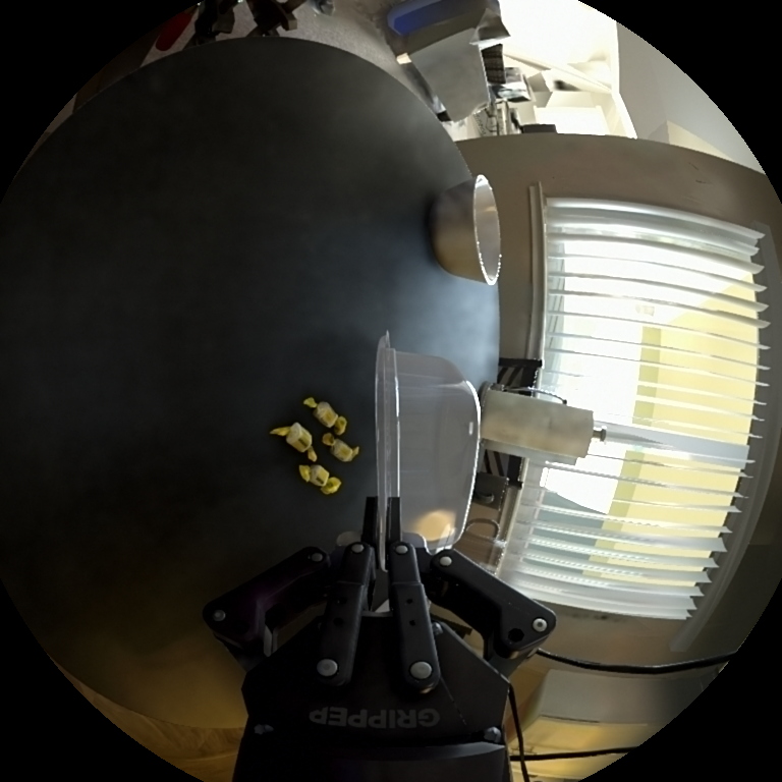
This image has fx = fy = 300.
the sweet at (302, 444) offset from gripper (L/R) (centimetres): 6.4 left
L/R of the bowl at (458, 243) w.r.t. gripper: right
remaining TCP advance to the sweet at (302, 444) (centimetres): 6.9
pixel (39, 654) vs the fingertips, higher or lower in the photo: lower
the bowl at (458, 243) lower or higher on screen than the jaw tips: higher
